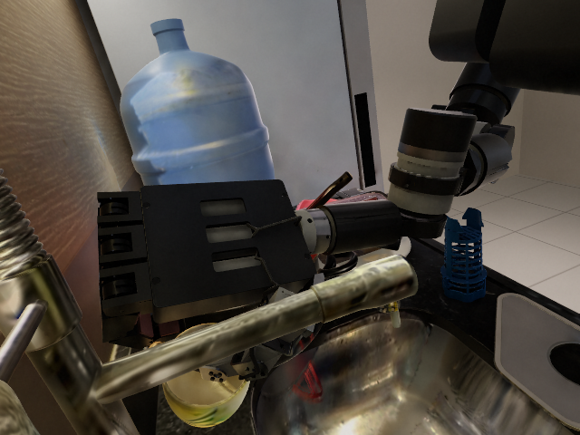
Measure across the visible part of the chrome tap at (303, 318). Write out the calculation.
Actual size ≈ 18.0 cm
Opposite edges: (99, 379), (417, 285)
Size in pixels = √((417 - 99)² + (379 - 285)²) = 332 px
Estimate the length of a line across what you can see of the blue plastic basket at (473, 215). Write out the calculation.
Actual size ≈ 13.2 cm
Opposite edges: (463, 215), (463, 301)
Size in pixels = 301 - 215 = 86 px
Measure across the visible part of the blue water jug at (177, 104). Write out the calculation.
Actual size ≈ 24.8 cm
Opposite edges: (120, 114), (254, 93)
Size in pixels = √((254 - 120)² + (114 - 93)²) = 136 px
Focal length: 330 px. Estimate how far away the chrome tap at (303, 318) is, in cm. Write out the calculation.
Depth = focal length × actual size / size in pixels = 330 × 18.0 / 332 = 17.9 cm
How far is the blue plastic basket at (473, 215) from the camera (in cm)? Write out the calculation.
Depth = focal length × actual size / size in pixels = 330 × 13.2 / 86 = 50.7 cm
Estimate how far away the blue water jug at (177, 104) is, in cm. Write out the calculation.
Depth = focal length × actual size / size in pixels = 330 × 24.8 / 136 = 60.2 cm
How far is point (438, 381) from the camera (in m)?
0.530
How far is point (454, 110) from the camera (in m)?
0.607
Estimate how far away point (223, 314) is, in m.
0.406
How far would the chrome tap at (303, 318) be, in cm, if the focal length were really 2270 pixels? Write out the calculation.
Depth = focal length × actual size / size in pixels = 2270 × 18.0 / 332 = 123.1 cm
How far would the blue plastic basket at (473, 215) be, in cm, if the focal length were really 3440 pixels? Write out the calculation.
Depth = focal length × actual size / size in pixels = 3440 × 13.2 / 86 = 528.0 cm
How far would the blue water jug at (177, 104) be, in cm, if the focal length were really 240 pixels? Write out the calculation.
Depth = focal length × actual size / size in pixels = 240 × 24.8 / 136 = 43.8 cm
